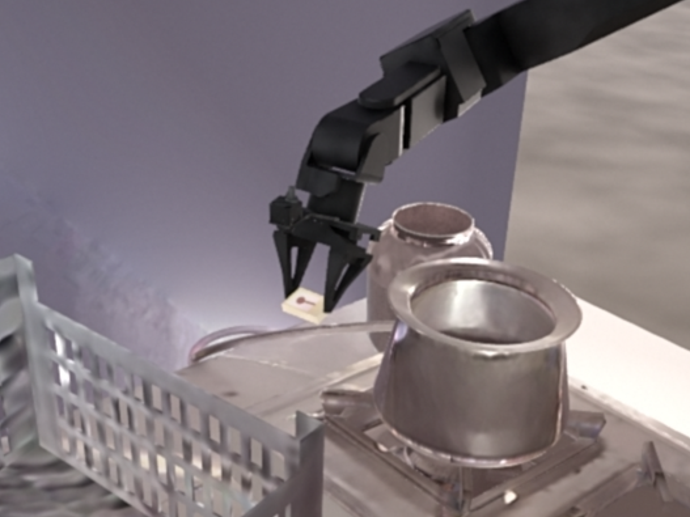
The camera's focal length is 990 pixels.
- In terms of depth, which comes first from the camera: the steel pot at [485, 363] or the gas hose at [211, 350]?
- the steel pot
- Need depth of pixel [386, 89] from the camera.
- ~1.100 metres
- camera to pixel [626, 456] distance pls
- ~0.898 metres
- Pixel [398, 79] is how far from the camera?
- ~1.132 metres
- Is pixel [481, 292] nearer to the point the photo was taken from than pixel [474, 416]?
- no
